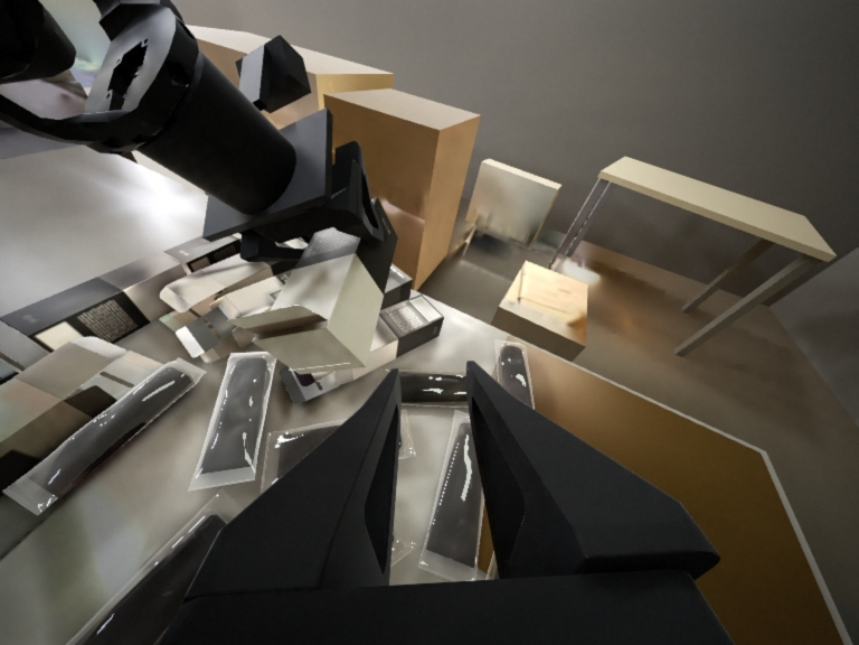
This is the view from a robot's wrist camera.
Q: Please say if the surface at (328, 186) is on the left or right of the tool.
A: Left, no doubt.
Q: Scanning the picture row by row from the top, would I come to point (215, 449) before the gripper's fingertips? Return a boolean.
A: False.
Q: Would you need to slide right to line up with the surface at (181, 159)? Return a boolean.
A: False
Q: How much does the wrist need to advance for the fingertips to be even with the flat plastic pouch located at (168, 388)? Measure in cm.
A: About 15.6 cm, forward only.
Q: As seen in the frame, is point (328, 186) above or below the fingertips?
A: In the frame, point (328, 186) is above the fingertips.
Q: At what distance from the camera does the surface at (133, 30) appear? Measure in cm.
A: Estimated at 12.3 cm.
